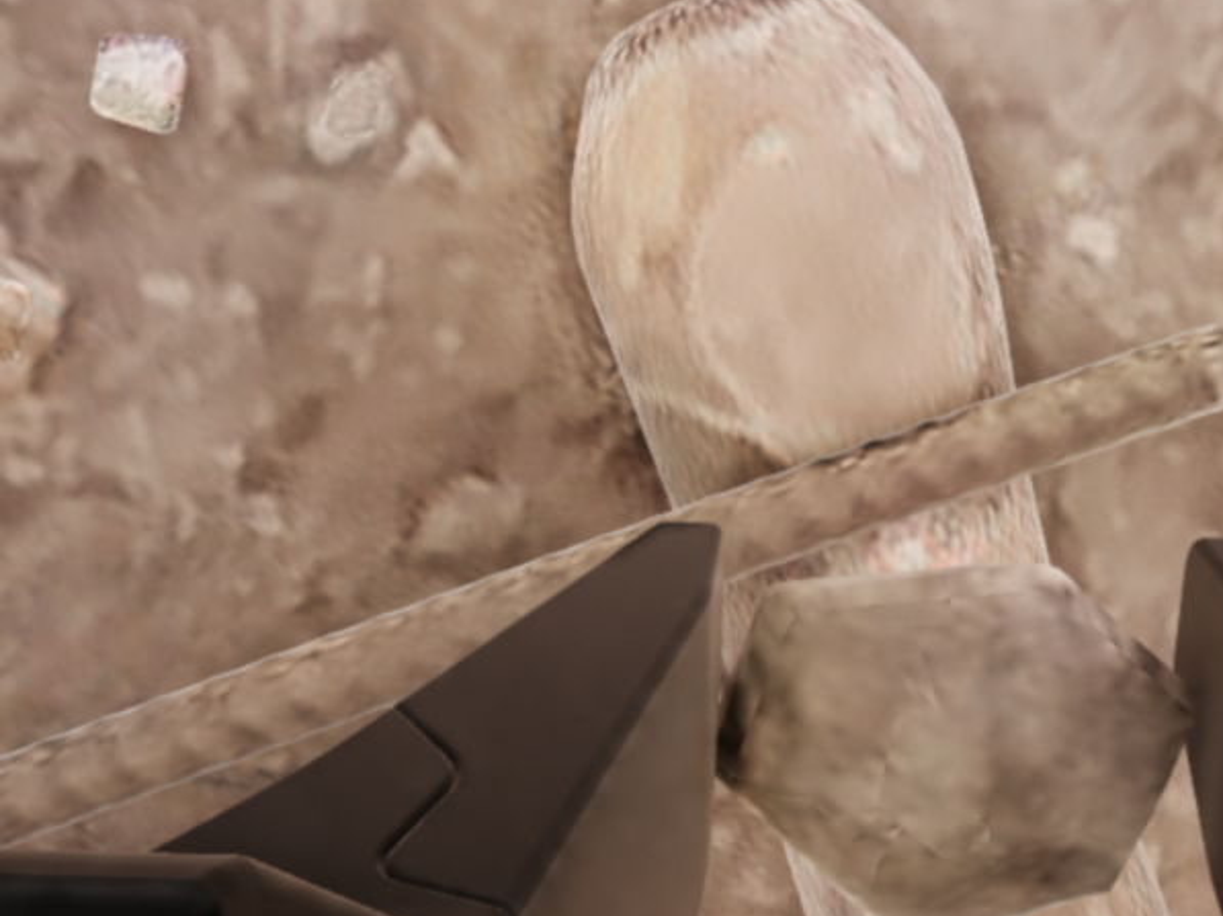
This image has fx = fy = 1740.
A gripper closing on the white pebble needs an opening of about 1.2 centimeters.
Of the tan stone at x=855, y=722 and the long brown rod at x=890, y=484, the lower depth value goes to the tan stone.
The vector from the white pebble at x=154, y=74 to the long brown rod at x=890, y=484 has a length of 11.5 centimeters.
